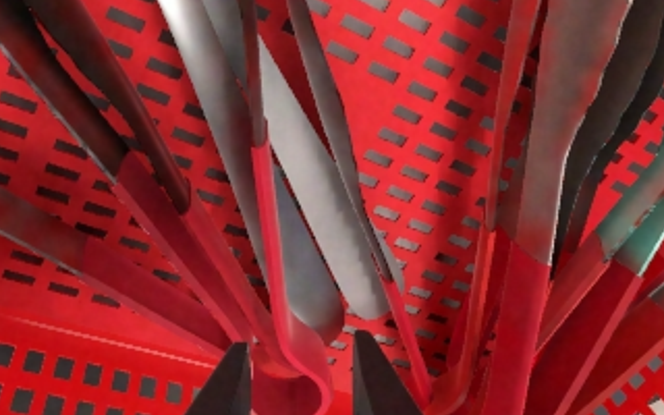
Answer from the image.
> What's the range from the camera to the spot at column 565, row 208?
Roughly 21.6cm.
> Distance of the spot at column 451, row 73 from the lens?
That's 21.9cm.
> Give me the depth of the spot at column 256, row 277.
It's about 25.4cm away.
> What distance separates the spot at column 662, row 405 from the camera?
Approximately 34.5cm.
